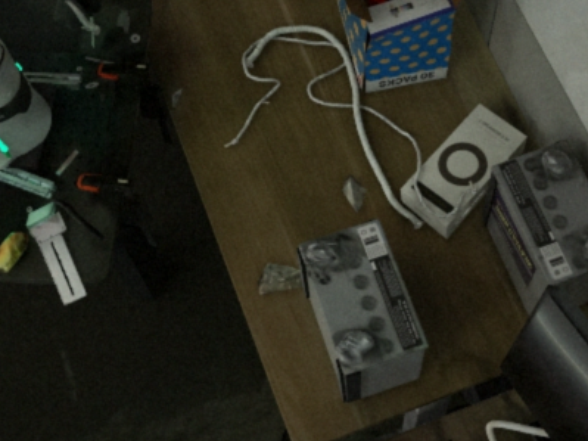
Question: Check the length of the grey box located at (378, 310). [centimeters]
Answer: Looks like 28 cm.

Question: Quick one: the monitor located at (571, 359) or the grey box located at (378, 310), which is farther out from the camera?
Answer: The grey box is the farther one.

